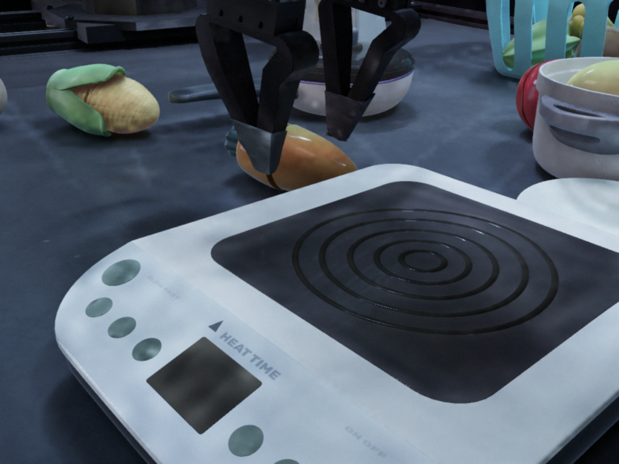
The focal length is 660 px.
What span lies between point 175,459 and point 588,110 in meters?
0.285

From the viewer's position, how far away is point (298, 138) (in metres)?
0.345

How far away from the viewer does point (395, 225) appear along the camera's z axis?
25.2 centimetres

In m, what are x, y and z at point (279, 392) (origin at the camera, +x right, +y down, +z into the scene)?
(-0.008, 0.041, 0.168)

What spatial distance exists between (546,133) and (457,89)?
0.221 meters

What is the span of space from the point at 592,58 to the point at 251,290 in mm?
327

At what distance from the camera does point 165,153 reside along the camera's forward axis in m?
0.422

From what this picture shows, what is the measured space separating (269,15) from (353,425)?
0.176 metres

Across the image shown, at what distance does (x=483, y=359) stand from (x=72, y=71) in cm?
36.6

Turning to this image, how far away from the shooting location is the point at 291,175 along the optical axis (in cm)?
34.4

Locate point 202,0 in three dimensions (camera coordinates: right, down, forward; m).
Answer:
(-0.142, -0.309, 0.883)

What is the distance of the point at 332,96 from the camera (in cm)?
37.6

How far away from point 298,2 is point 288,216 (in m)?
0.091

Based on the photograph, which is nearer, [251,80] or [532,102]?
[251,80]

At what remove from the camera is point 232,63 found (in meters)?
0.302

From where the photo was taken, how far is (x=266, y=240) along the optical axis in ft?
0.782

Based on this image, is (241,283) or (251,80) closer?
(241,283)

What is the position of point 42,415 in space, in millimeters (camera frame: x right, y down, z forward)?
(-82, 56, 203)

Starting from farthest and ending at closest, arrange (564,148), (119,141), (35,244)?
(119,141) > (564,148) > (35,244)

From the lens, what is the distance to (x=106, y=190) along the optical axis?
0.366 meters

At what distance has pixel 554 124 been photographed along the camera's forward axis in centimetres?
35.1

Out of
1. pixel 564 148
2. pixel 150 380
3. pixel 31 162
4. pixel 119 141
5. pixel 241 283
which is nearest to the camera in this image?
pixel 150 380

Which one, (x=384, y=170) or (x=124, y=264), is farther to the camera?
(x=384, y=170)
